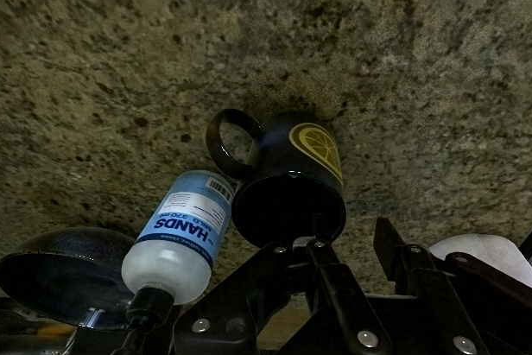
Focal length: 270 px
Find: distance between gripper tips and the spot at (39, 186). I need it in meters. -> 0.361
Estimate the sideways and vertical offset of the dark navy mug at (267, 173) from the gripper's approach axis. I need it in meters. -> left 0.053, up 0.035
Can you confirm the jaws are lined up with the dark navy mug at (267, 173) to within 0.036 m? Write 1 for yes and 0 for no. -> 0
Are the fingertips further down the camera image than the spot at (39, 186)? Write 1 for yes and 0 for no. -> 1
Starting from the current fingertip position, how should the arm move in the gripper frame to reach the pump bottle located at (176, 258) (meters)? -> left 0.124, down 0.033, forward 0.017
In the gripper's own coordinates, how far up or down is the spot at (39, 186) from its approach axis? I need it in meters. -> down 0.014
